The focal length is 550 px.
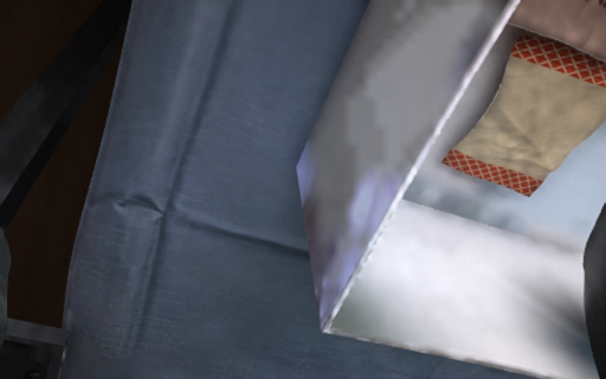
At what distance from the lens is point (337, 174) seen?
0.21 m

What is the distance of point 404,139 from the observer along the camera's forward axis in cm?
15.6

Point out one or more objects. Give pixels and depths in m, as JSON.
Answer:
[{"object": "small beige snack packet", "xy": [540, 120], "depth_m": 0.251}]

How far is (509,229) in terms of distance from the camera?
0.31 metres

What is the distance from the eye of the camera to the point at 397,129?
0.534 ft

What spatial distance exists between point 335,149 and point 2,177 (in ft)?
1.15

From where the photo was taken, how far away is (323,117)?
256mm

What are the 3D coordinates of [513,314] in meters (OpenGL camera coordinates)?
(0.088, -0.053, -0.231)

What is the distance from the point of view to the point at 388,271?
0.736ft

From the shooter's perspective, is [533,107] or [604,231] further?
[533,107]

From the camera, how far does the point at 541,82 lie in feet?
0.80

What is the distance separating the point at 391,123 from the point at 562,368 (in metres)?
0.12

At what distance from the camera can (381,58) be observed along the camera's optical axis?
0.645 feet

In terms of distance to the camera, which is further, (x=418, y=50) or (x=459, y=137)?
(x=459, y=137)

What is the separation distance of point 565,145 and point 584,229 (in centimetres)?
8.0

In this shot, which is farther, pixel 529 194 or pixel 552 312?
pixel 529 194

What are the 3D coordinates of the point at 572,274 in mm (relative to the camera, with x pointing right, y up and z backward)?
(144, -45, -293)
